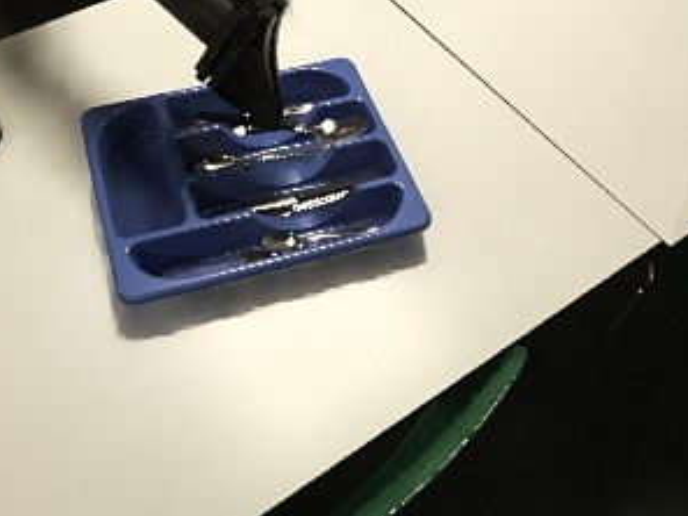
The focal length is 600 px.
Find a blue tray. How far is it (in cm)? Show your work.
Pixel: (149, 221)
Endpoints: (97, 210), (394, 146)
Size in pixels = √((394 - 97)² + (210 - 146)²) = 304 px
Actual size ≈ 34.6 cm
Depth = focal length × actual size / size in pixels = 600 × 34.6 / 304 = 68.3 cm
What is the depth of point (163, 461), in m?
0.571
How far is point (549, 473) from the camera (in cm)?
132.1
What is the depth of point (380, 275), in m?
0.674
